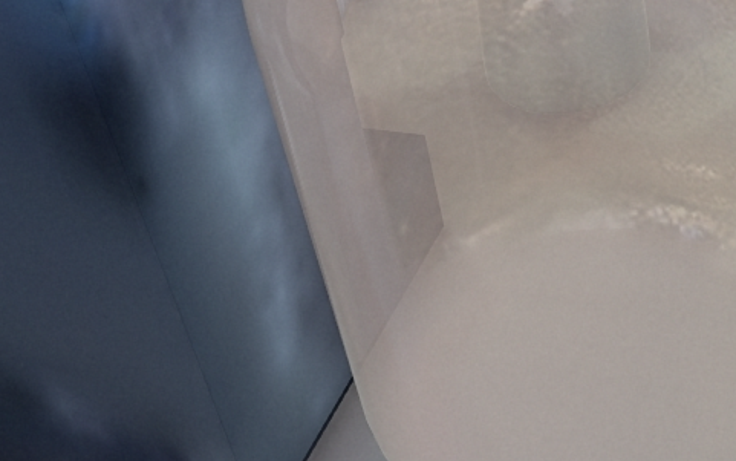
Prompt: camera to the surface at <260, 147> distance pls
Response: approximately 39.6 centimeters

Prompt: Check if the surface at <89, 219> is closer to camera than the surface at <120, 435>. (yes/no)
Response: yes

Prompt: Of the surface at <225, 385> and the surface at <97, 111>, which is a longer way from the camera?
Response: the surface at <225, 385>

